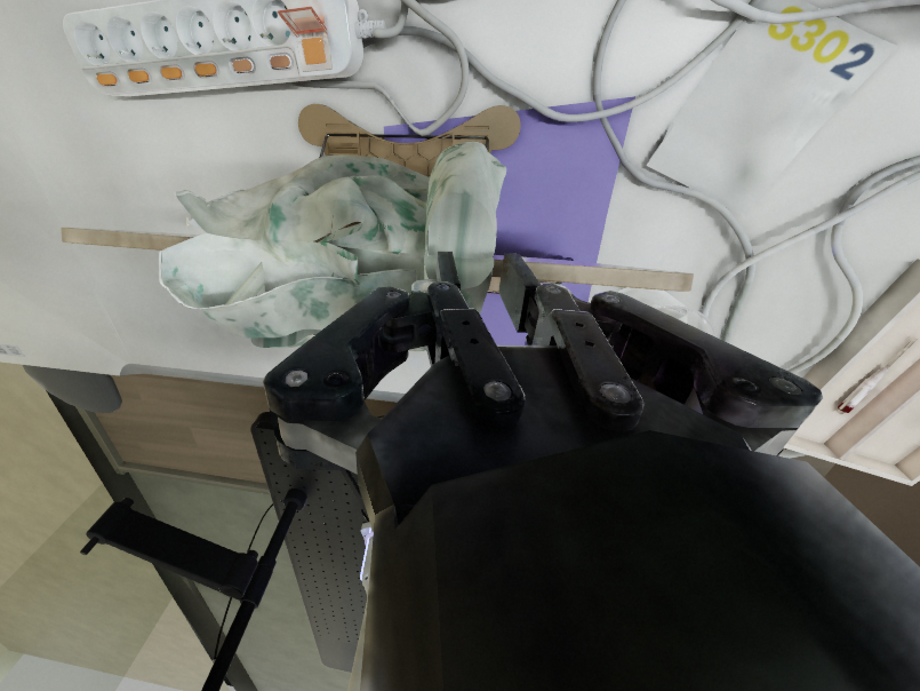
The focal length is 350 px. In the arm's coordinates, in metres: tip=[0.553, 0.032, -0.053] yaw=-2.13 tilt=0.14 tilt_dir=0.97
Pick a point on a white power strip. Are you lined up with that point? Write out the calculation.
White power strip: at (239, 21)
Spot straight below the gripper: (475, 259)
Gap right in the image ≈ -0.244 m
Gap up in the image ≈ 0.145 m
Image right, in the arm's axes = (cos(yaw), sin(yaw)) = (cos(-2.13), sin(-2.13)) = (-0.531, -0.848)
Image up, in the arm's axes = (-sin(yaw), cos(yaw)) = (0.848, -0.531)
Move = gap right × image right + gap up × image up = -0.244 × (-0.531, -0.848) + 0.145 × (0.848, -0.531) = (0.253, 0.130) m
Goal = tip + move = (0.553, 0.032) + (0.253, 0.130) = (0.806, 0.162) m
Distance to move = √(0.253² + 0.130²) = 0.284 m
Lined up (within 0.02 m)? 0.284 ≥ 0.02, so no
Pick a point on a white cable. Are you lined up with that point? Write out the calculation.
White cable: at (598, 114)
Spot straight below the gripper: (475, 259)
Gap right in the image ≈ 0.119 m
Gap up in the image ≈ 0.068 m
Image right, in the arm's axes = (cos(yaw), sin(yaw)) = (cos(-2.13), sin(-2.13)) = (-0.531, -0.848)
Image up, in the arm's axes = (-sin(yaw), cos(yaw)) = (0.848, -0.531)
Move = gap right × image right + gap up × image up = 0.119 × (-0.531, -0.848) + 0.068 × (0.848, -0.531) = (-0.006, -0.137) m
Goal = tip + move = (0.553, 0.032) + (-0.006, -0.137) = (0.547, -0.105) m
Distance to move = √((-0.006)² + (-0.137)²) = 0.137 m
Lined up (within 0.02 m)? 0.137 ≥ 0.02, so no
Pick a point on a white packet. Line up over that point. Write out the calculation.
White packet: at (756, 66)
Spot straight below the gripper: (475, 259)
Gap right in the image ≈ 0.256 m
Gap up in the image ≈ 0.112 m
Image right, in the arm's axes = (cos(yaw), sin(yaw)) = (cos(-2.13), sin(-2.13)) = (-0.531, -0.848)
Image up, in the arm's axes = (-sin(yaw), cos(yaw)) = (0.848, -0.531)
Move = gap right × image right + gap up × image up = 0.256 × (-0.531, -0.848) + 0.112 × (0.848, -0.531) = (-0.041, -0.277) m
Goal = tip + move = (0.553, 0.032) + (-0.041, -0.277) = (0.512, -0.245) m
Distance to move = √((-0.041)² + (-0.277)²) = 0.280 m
Already lined up (within 0.02 m)? 0.280 ≥ 0.02, so no
